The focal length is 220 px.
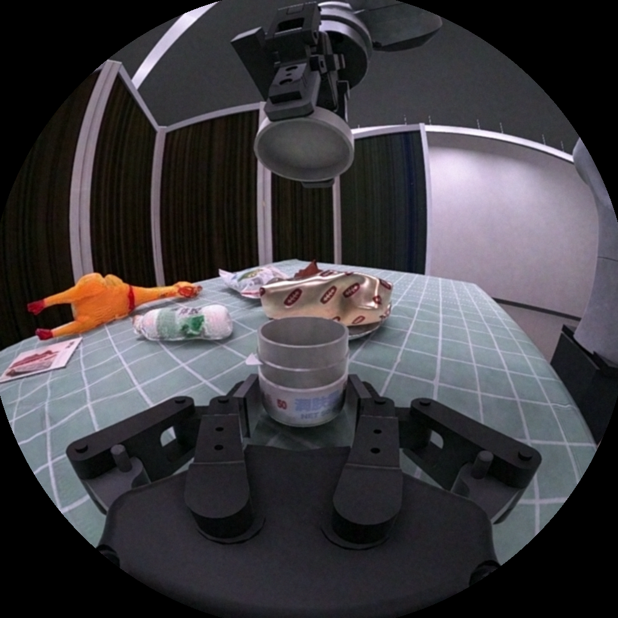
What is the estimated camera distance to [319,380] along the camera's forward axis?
3.67 inches

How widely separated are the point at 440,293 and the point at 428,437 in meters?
0.451

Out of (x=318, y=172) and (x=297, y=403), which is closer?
(x=297, y=403)

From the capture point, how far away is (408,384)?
15.2cm

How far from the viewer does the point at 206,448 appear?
0.141 ft

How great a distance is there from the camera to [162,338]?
0.201 meters

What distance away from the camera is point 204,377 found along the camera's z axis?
0.158 m

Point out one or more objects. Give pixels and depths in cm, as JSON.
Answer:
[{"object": "orange rubber chicken", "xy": [114, 297], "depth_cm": 24.8}, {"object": "white green bottle", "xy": [186, 317], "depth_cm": 20.3}, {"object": "picture card", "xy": [62, 348], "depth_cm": 15.7}, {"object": "jar", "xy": [291, 358], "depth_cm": 9.0}, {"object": "foil package", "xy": [279, 296], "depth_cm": 23.0}]

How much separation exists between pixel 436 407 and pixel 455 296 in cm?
44.6

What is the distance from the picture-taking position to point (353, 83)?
0.119 m

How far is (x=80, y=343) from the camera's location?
0.182m

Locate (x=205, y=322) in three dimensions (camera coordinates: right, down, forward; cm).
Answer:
(-10.3, 1.4, 20.4)

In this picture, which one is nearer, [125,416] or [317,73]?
[317,73]

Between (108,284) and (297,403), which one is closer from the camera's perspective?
(297,403)

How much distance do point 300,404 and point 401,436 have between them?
0.154 feet

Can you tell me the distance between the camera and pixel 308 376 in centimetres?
9.1

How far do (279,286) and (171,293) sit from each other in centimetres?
24.8

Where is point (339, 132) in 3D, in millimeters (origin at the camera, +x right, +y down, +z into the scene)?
(14, -81, 78)
